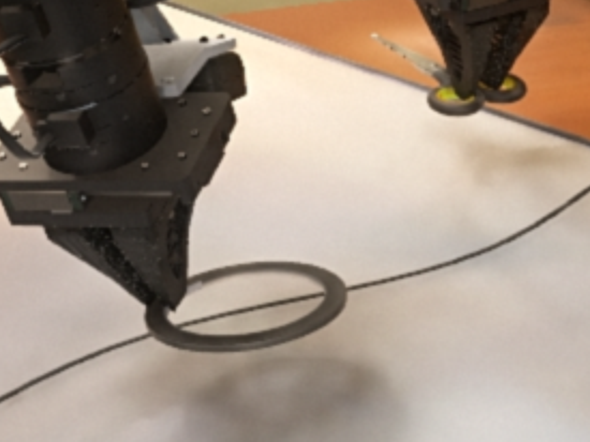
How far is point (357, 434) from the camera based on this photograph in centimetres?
59.3

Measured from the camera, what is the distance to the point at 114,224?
572 mm

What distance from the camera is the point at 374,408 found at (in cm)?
61.2

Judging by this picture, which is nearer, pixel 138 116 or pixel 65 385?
pixel 138 116

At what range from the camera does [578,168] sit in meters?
0.871

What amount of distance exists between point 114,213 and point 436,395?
0.176m

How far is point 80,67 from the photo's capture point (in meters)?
0.533

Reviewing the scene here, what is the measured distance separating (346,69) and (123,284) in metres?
0.552

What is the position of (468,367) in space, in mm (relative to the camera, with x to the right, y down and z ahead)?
(86, 72, 639)

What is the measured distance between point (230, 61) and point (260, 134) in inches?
13.99

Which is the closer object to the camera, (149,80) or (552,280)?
(149,80)

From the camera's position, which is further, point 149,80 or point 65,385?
point 65,385

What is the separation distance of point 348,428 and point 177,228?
126 mm

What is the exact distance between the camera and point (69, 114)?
542 millimetres

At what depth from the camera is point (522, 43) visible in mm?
844

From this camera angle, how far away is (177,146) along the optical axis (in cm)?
56.7

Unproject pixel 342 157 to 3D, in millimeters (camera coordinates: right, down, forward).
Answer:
(34, -45, 932)
